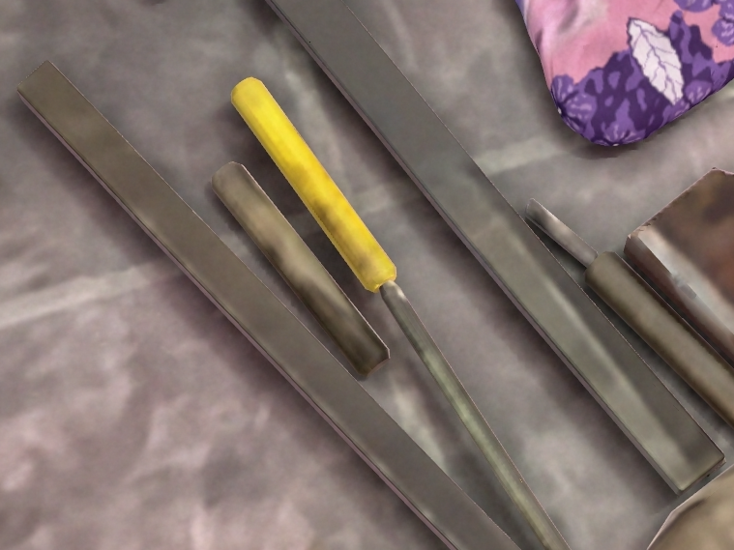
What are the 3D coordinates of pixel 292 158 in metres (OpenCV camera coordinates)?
(-0.022, -0.034, 0.796)

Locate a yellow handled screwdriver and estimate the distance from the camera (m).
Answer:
[356, 254], 0.788 m

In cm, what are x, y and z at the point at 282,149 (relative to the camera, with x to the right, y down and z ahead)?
(-2.5, -3.7, 79.7)

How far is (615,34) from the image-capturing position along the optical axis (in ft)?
2.642

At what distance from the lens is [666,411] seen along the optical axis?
2.553 feet

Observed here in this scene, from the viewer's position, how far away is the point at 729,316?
2.557ft

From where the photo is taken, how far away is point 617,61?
805mm

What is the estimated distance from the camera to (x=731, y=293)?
781 mm

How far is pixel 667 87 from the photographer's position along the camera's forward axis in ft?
2.626

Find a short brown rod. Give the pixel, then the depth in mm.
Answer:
[373, 351], 791 mm

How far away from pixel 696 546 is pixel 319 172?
6.09 inches

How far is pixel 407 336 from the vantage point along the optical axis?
0.785 metres

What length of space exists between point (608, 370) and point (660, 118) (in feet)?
0.257

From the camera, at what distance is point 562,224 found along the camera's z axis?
802 millimetres

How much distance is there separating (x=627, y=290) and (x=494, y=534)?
8.3cm
